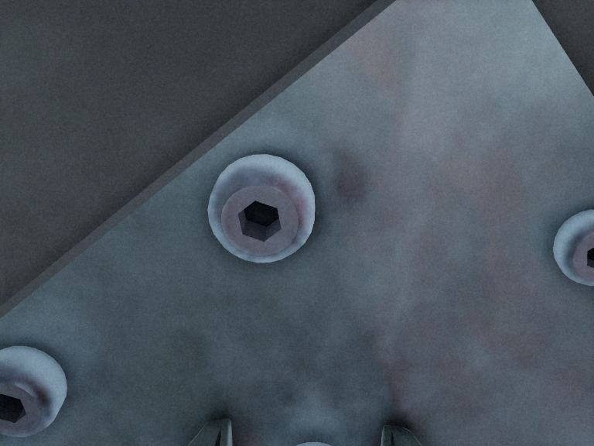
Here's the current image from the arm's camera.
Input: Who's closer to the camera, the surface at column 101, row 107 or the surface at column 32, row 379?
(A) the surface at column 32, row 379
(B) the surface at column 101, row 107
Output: A
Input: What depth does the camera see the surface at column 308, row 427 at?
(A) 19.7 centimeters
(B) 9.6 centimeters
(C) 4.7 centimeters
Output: B
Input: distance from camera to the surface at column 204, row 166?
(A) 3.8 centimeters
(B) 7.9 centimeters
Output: B
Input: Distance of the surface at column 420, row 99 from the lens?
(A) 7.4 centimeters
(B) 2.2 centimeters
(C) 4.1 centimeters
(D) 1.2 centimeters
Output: A
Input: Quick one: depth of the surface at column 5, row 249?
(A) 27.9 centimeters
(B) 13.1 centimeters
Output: B
